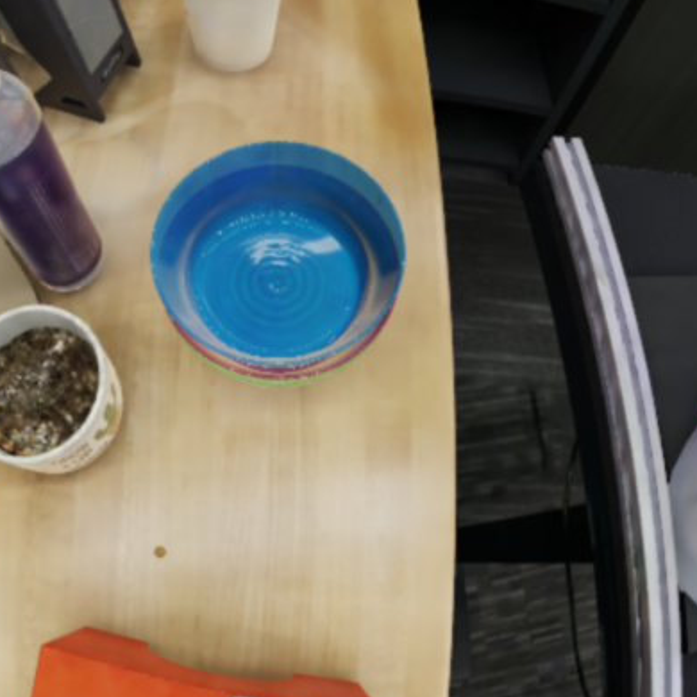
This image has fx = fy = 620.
Input: width of the blue bowl at (242,229)? Give it in mm. Number only.
Output: 120
